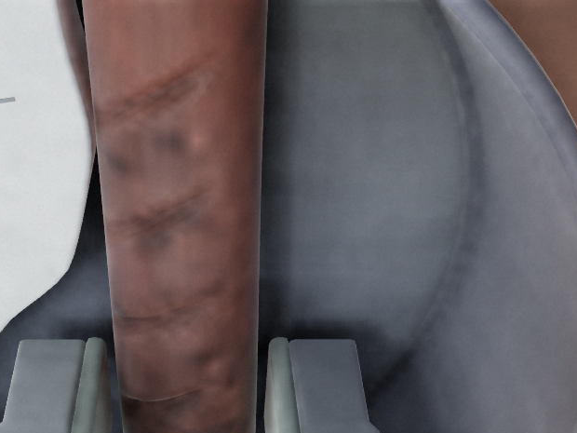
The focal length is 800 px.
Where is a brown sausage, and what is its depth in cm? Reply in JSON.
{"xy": [154, 220], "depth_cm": 9.0}
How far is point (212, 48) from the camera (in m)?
0.08
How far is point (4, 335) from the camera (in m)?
0.12
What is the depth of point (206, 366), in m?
0.10
